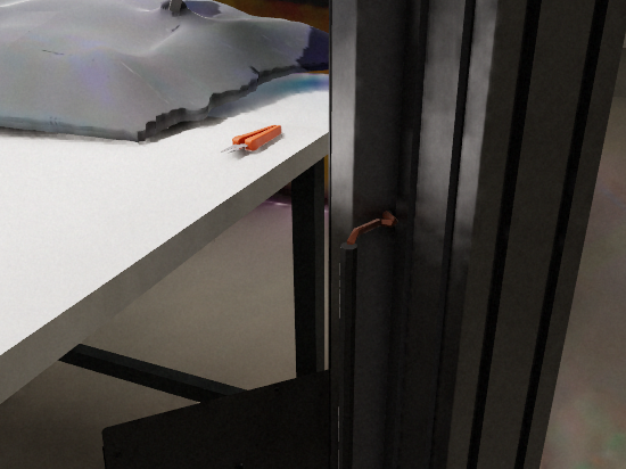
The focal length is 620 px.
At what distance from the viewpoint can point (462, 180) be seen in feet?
1.034

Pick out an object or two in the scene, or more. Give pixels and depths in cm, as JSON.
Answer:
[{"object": "grey cloth", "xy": [100, 66], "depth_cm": 66.0}, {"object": "orange handled thread snips", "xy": [238, 141], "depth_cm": 61.1}]

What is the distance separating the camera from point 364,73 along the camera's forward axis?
0.346 meters

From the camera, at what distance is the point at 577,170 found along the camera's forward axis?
0.326 metres

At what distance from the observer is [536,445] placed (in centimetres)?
41.0

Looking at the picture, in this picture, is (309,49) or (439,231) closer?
(439,231)

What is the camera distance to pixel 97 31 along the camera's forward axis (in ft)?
2.421

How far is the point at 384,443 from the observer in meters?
0.468

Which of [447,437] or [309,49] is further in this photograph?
[309,49]

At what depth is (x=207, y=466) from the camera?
78.6 centimetres

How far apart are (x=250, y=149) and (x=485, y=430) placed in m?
0.349

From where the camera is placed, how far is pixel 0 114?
65.7cm

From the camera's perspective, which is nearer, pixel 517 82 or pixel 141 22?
pixel 517 82

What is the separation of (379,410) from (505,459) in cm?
9.5

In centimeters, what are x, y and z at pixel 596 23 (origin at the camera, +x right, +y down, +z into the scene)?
(14.1, -10.5, 30.4)

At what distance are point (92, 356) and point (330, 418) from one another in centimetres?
96.0

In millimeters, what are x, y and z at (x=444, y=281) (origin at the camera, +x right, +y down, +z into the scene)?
(76, 27, 353)

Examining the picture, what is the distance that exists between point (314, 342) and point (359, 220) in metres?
0.694
